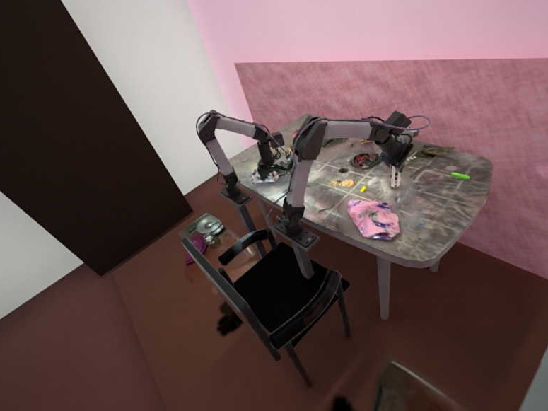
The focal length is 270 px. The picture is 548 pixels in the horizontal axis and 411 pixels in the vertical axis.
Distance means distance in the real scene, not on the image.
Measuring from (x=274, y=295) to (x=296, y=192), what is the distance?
59.3cm

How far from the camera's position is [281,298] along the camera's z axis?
50.15 inches

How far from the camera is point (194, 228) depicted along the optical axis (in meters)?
2.43

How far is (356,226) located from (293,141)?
0.42 m

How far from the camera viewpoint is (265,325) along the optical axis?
119.2 cm

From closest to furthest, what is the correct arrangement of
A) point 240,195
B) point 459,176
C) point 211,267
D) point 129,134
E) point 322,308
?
point 211,267 → point 322,308 → point 459,176 → point 240,195 → point 129,134

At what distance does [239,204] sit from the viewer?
1346mm

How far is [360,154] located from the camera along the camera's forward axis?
4.535 feet

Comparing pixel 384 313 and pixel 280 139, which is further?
pixel 384 313

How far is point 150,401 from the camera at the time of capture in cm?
152.2

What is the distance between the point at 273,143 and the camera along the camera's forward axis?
4.187 ft

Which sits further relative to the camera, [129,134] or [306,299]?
[129,134]

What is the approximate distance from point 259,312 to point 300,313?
12.22 inches

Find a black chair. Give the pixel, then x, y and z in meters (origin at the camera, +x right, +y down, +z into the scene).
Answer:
(266, 305), at (-0.034, 0.474, 1.266)

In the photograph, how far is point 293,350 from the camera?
3.537ft

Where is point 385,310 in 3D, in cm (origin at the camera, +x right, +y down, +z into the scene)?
(57.7, 54.5, 140.9)

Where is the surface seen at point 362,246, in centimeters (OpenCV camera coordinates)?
(33.4, 15.5, 101.8)

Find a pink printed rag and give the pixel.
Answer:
[365, 220]

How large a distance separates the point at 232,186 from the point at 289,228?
0.43 meters
